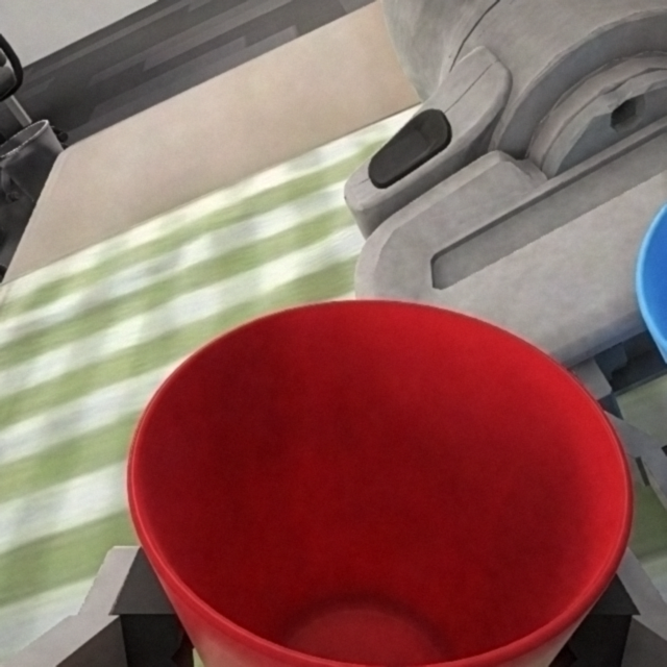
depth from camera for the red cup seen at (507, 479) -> 11.5 centimetres.
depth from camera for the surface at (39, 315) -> 52.1 centimetres.
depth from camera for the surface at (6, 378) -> 47.0 centimetres.
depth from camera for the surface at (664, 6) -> 18.4 centimetres.
